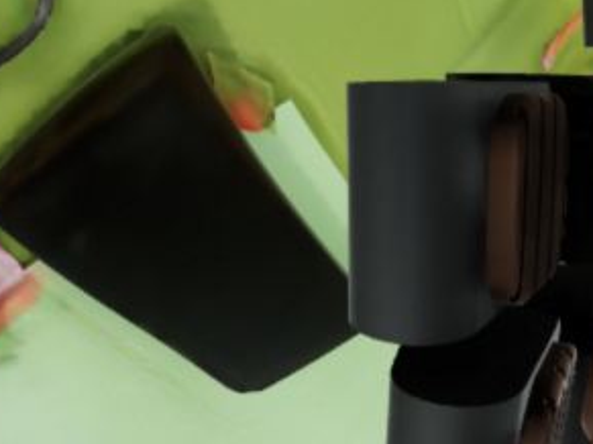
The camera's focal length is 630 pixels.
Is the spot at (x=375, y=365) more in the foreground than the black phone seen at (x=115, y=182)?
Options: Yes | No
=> No
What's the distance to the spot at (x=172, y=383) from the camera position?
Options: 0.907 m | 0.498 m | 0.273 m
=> 0.273 m
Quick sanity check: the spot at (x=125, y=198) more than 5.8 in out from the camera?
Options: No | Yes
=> Yes
